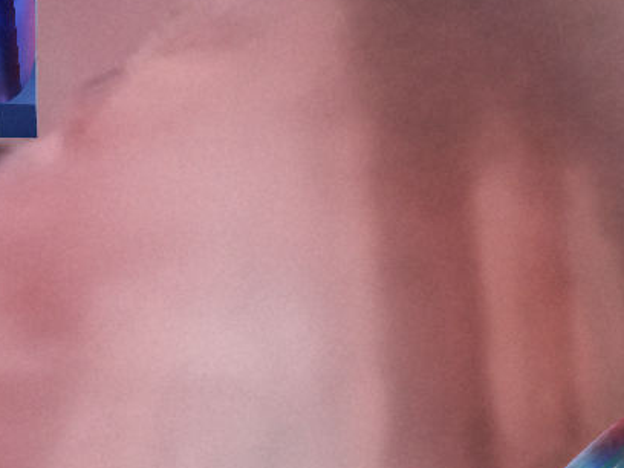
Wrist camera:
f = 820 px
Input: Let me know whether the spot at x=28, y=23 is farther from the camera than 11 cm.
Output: Yep.
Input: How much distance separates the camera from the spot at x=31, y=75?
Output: About 17.3 cm.
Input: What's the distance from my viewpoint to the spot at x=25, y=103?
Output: About 17.0 cm.
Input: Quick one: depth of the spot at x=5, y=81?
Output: About 16.3 cm.
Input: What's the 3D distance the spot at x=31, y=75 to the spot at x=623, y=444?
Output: About 14.6 cm.
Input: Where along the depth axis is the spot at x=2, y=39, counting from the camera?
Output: About 15.1 cm.
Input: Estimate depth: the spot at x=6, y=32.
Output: About 15.0 cm.
